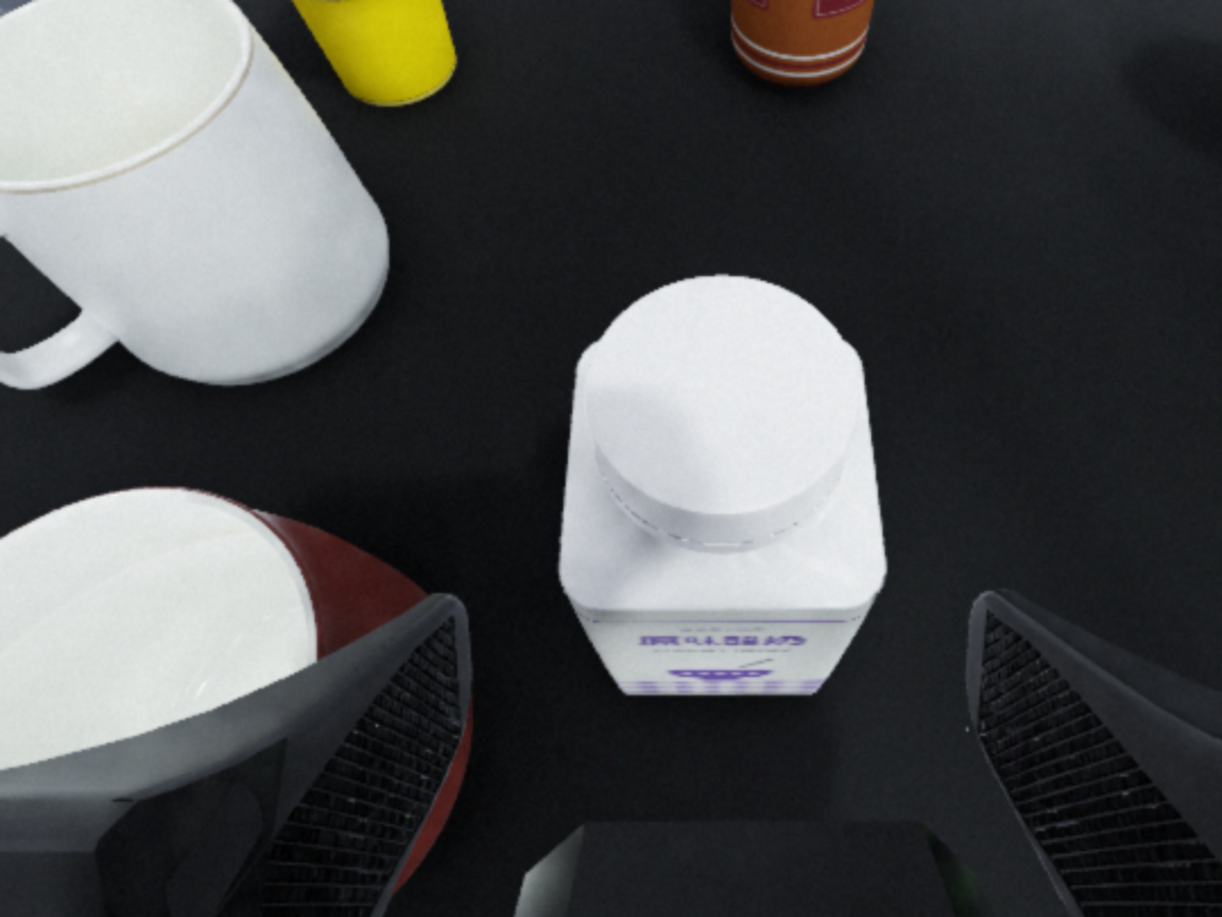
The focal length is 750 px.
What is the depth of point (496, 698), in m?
0.206
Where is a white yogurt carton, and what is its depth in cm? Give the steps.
Position in the image: (729, 567)
Edge pixels: (566, 485), (875, 485)
Apparent size = 875 - 566 = 309 px
Real size ≈ 5.2 cm
Distance from the camera = focal length × real size / apparent size = 750 × 5.2 / 309 = 12.6 cm
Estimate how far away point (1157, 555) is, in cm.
22.2
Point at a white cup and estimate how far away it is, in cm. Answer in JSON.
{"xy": [125, 150], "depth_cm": 25.2}
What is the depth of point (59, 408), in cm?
25.2
